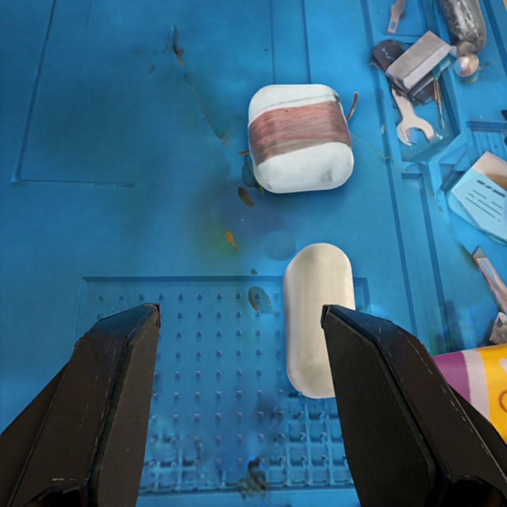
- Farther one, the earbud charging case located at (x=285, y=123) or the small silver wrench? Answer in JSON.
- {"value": "small silver wrench"}
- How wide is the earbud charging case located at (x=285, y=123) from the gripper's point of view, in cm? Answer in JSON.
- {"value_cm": 4.6}
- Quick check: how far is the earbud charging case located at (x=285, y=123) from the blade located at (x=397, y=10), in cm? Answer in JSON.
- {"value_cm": 12.5}
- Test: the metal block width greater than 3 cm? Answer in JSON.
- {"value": false}
